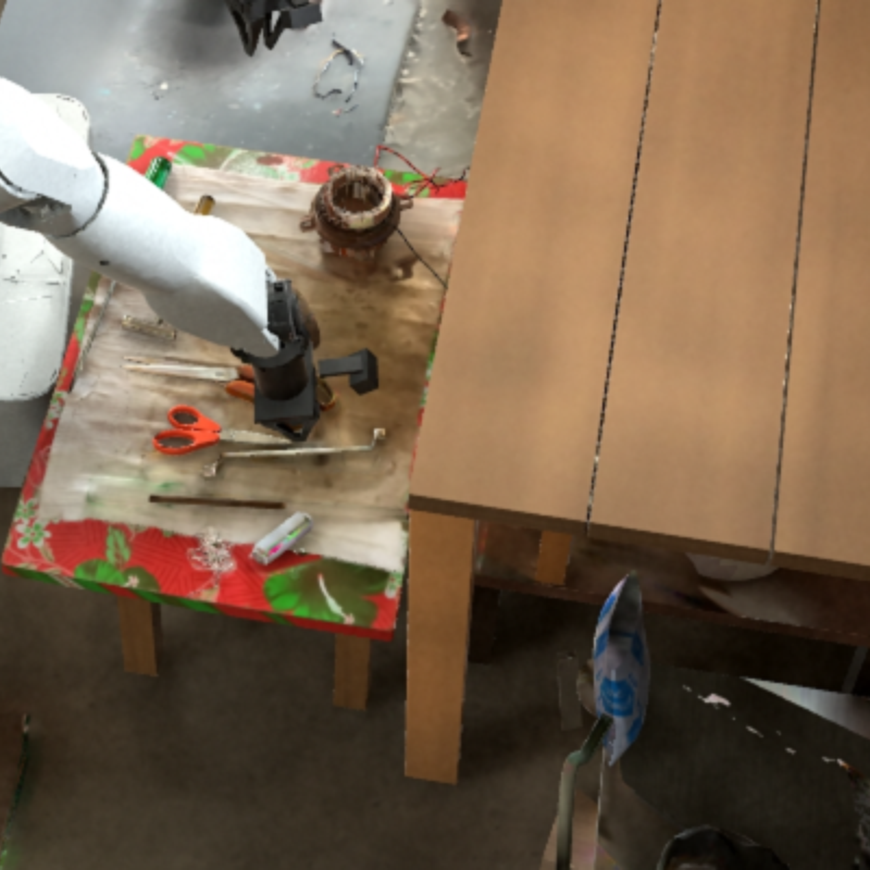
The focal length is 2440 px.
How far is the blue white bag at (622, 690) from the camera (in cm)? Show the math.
Actual size ≈ 18.9 cm
Opposite edges: (622, 581), (622, 752)
Size in the image = 752 - 581 = 171 px
Distance = focal length · actual size / size in the image = 2440 · 18.9 / 171 = 269.7 cm
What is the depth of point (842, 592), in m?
2.802
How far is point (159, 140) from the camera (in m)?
3.069
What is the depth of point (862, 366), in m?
2.303
